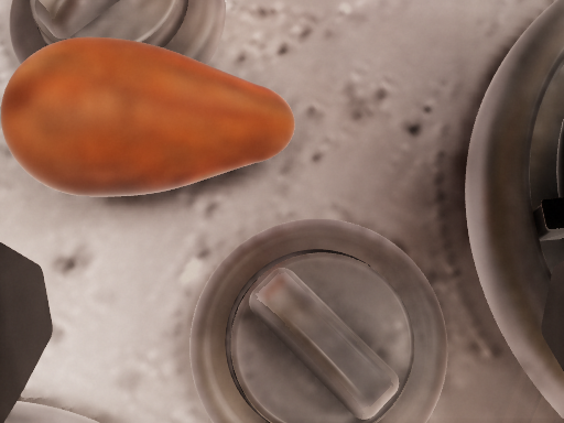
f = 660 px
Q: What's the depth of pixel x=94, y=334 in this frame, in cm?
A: Roughly 14 cm.
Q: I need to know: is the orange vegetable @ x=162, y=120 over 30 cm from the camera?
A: No.
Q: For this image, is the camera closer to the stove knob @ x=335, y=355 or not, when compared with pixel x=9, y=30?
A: Yes.
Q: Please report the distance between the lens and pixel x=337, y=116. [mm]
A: Roughly 157 mm.
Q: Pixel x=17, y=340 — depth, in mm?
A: Roughly 86 mm.
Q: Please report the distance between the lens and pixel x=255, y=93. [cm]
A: Roughly 14 cm.
